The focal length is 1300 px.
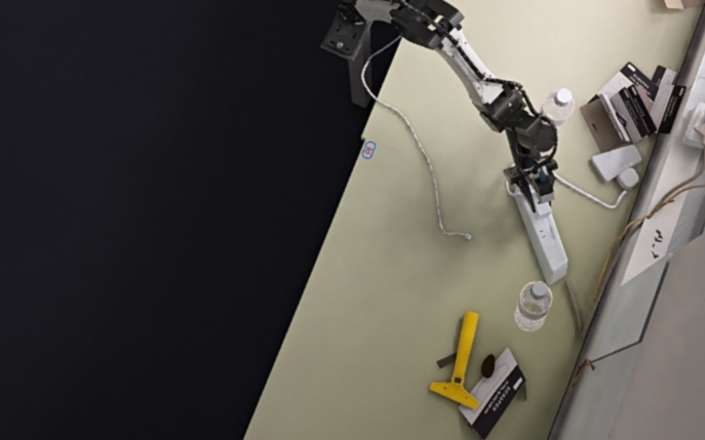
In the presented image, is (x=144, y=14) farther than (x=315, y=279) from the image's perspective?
Yes

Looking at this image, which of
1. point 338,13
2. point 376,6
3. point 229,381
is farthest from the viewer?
point 229,381

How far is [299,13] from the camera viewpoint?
3.701 metres

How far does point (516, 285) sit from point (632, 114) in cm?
44.6

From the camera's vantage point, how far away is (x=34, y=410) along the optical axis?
352.5cm

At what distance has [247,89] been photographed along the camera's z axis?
3666mm

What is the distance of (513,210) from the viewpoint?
2.837 metres

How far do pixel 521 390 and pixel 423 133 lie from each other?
23.39 inches

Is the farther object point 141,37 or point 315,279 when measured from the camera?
point 141,37

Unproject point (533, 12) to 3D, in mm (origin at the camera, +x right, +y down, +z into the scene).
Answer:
(404, -464, 2913)

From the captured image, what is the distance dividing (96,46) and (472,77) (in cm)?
151.1

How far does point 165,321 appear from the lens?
11.674 ft

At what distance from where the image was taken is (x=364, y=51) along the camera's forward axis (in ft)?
10.319

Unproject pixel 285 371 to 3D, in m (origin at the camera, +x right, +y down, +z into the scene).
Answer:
(-0.143, 0.325, 2.789)

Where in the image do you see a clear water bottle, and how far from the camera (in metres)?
[526, 314], 2.664 metres

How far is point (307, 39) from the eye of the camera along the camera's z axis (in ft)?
12.098

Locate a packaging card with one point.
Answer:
(667, 110)

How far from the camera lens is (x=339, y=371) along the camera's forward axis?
278.6 cm

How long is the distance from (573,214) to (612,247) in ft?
0.492
